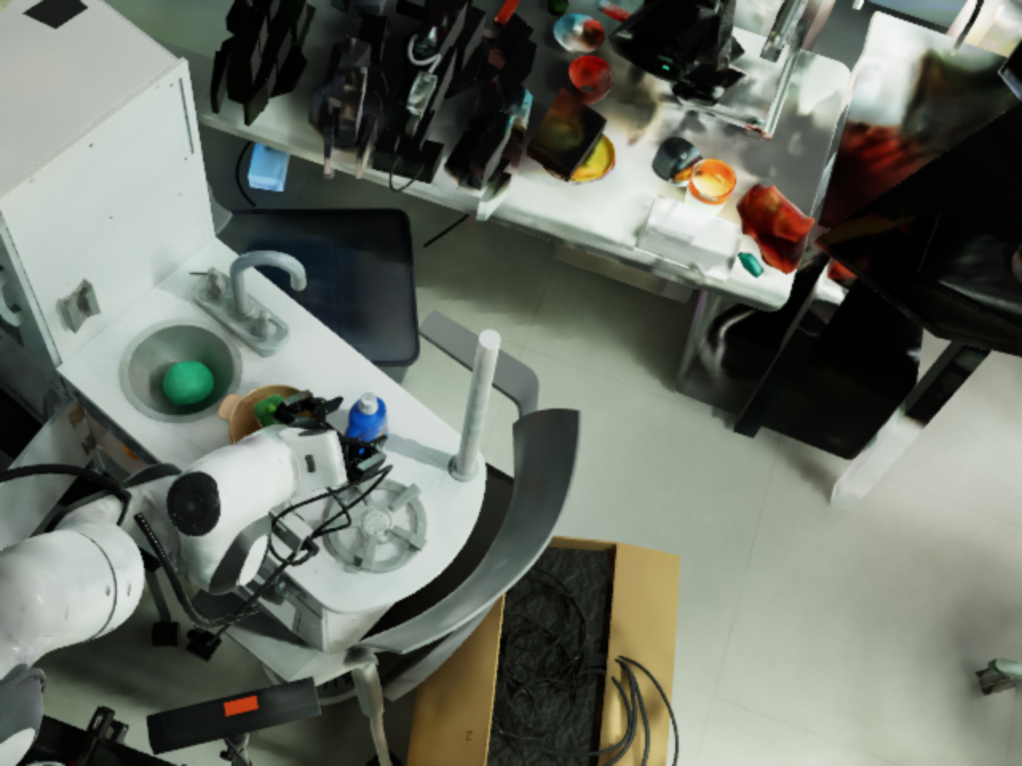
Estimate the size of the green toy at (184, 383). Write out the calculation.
Actual size ≈ 6.7 cm
Endpoints: (166, 393), (209, 371)
Size in pixels = √((209 − 166)² + (393 − 371)²) = 48 px
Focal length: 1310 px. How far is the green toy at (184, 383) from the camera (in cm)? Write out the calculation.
Depth = focal length × actual size ÷ size in pixels = 1310 × 6.7 ÷ 48 = 182.9 cm
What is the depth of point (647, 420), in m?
2.882
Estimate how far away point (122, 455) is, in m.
2.031
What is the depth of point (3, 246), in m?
1.543
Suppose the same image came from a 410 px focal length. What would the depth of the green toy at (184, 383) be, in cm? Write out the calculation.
Depth = focal length × actual size ÷ size in pixels = 410 × 6.7 ÷ 48 = 57.2 cm
